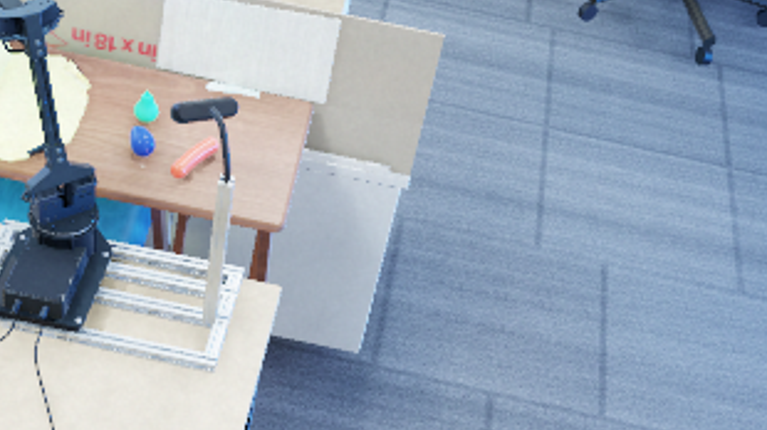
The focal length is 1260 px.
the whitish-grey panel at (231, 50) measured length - 30 cm
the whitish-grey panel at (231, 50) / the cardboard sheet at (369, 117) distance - 27 cm
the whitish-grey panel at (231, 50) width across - 15 cm
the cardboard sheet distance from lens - 225 cm
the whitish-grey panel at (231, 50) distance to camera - 221 cm
